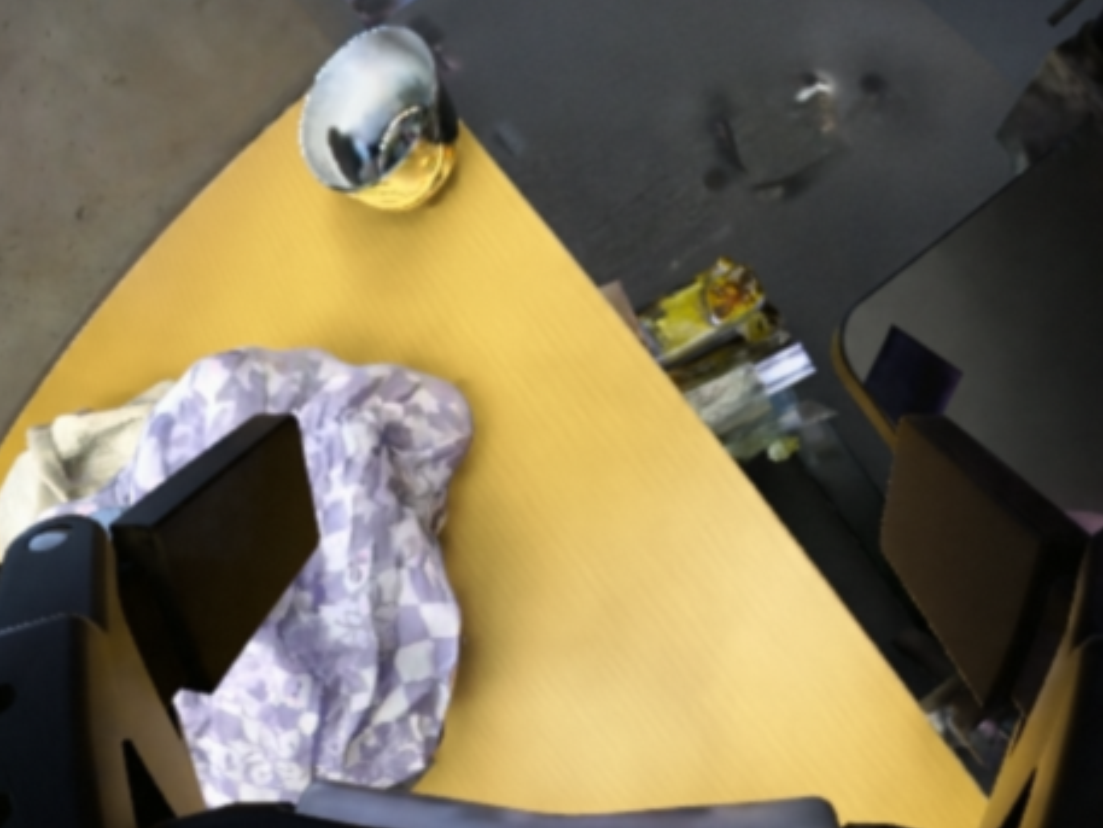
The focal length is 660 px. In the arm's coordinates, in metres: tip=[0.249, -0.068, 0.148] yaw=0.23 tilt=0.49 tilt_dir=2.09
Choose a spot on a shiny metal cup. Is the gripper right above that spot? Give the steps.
Shiny metal cup: at (356, 114)
Where the gripper would land: (675, 477)
Error right in the picture ~ -0.162 m
Error up in the picture ~ 0.187 m
Picture right, in the arm's axes = (cos(yaw), sin(yaw)) = (cos(0.23), sin(0.23)) = (0.974, 0.228)
Picture up, in the arm's axes = (-sin(yaw), cos(yaw)) = (-0.228, 0.974)
Move = error right * picture right + error up * picture up = -0.162 * (0.974, 0.228) + 0.187 * (-0.228, 0.974) = (-0.200, 0.145) m
Goal = tip + move = (0.249, -0.068) + (-0.200, 0.145) = (0.049, 0.077) m
Length of the move = sqrt((-0.200)**2 + 0.145**2) = 0.247 m
Lined up (within 0.02 m)? 0.247 >= 0.02, so no
